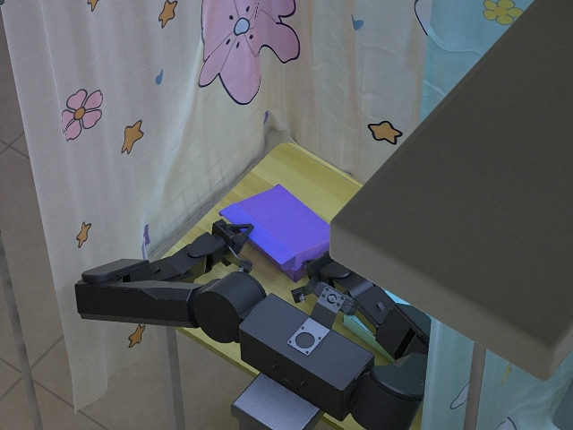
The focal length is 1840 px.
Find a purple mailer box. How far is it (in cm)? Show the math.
Position in the image: (288, 236)
Endpoints: (256, 250), (299, 200)
Size in the image = √((299 - 256)² + (250 - 200)²) = 66 px
True size ≈ 16.4 cm
Distance from the camera = focal length · true size / size in the image = 1840 · 16.4 / 66 = 457.2 cm
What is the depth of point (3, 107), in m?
5.742
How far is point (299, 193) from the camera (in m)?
4.565
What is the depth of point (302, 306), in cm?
435.0
